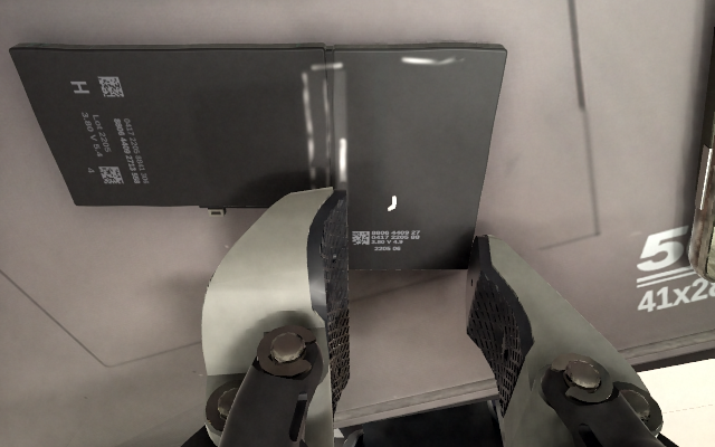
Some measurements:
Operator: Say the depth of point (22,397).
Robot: 16.8 cm
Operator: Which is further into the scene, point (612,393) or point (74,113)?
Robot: Point (74,113)
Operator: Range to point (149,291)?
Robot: 13.7 cm
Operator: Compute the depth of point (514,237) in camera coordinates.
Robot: 12.6 cm
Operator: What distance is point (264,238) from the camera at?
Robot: 8.0 cm
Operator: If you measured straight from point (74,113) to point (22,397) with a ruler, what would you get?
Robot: 12.3 cm
